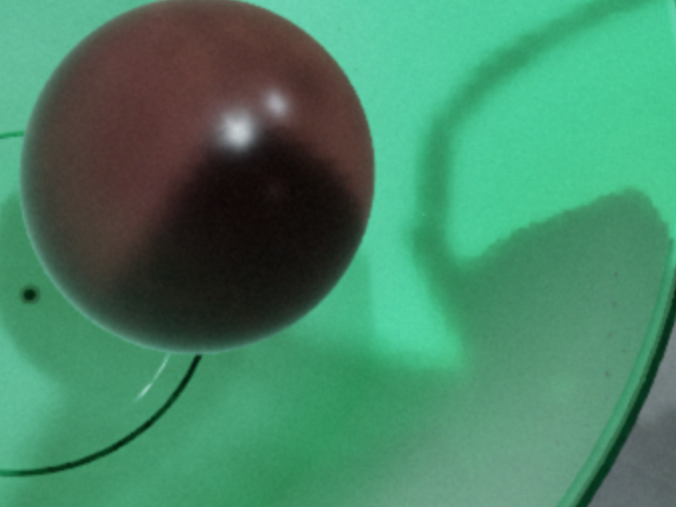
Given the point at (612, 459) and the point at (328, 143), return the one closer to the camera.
The point at (612, 459), I think.

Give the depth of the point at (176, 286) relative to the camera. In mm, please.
Its depth is about 141 millimetres.

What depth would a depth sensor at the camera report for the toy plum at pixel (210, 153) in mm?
137 millimetres.

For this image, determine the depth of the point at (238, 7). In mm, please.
The point at (238, 7) sits about 151 millimetres away.

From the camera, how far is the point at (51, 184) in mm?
It's about 144 millimetres away.

